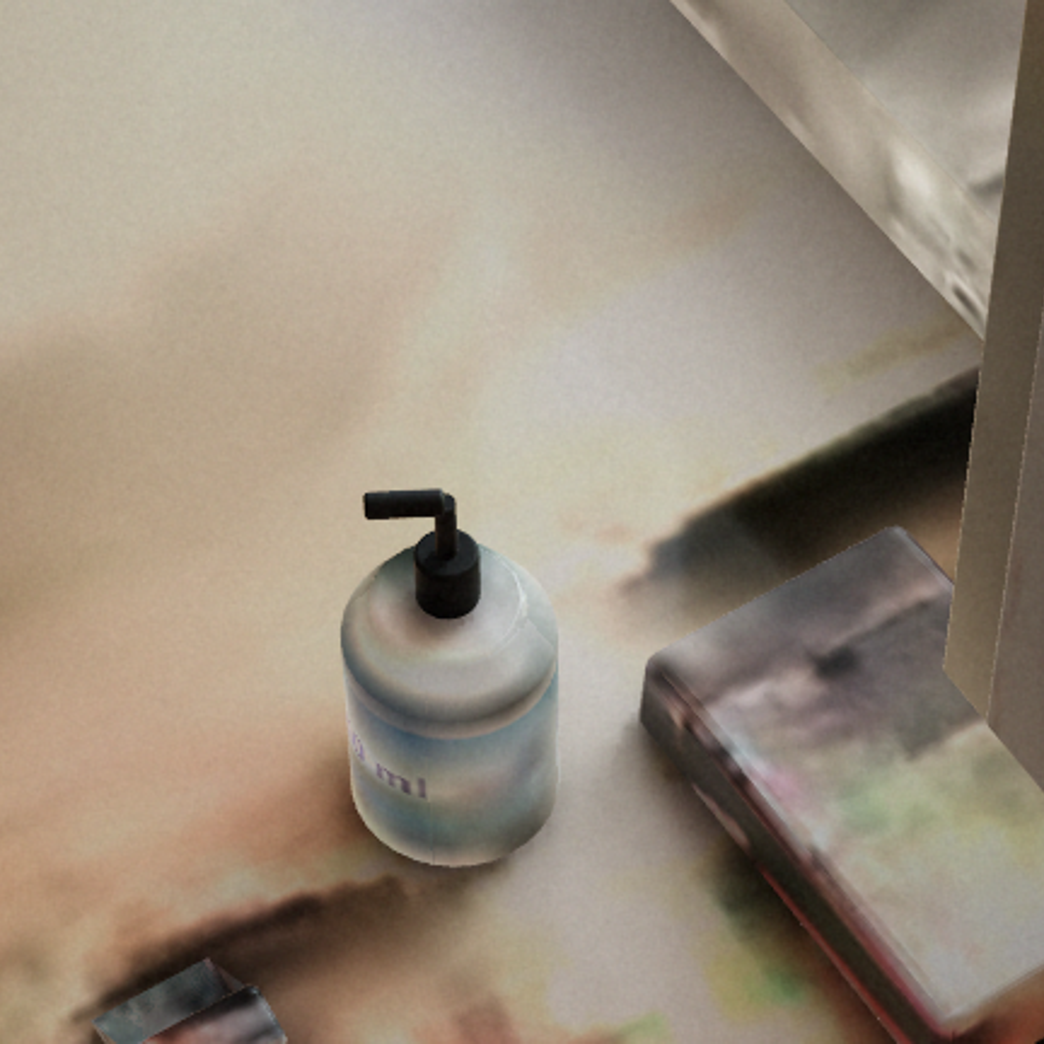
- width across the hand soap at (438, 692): 0.08 m
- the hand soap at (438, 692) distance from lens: 1.56 m
